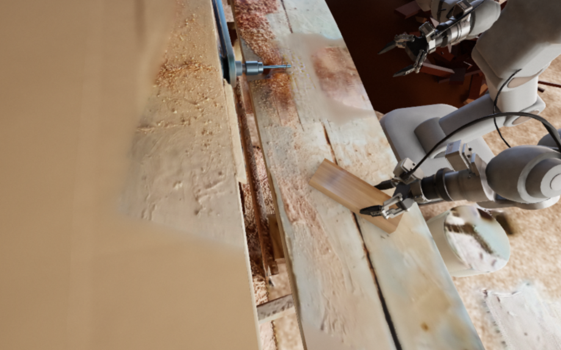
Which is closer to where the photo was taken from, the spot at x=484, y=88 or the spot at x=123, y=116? The spot at x=123, y=116
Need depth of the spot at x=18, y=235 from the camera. 47.1 cm
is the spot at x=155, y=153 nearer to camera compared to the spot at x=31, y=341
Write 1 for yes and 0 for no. 0
